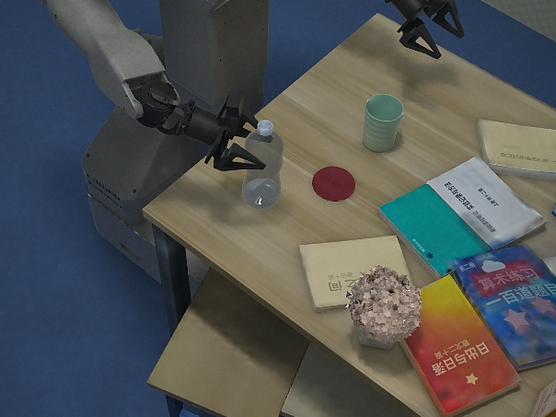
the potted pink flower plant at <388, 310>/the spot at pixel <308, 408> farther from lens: the spot at pixel <308, 408>
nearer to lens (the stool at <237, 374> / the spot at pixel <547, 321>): the spot at pixel <547, 321>
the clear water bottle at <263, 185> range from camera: 1.41 m
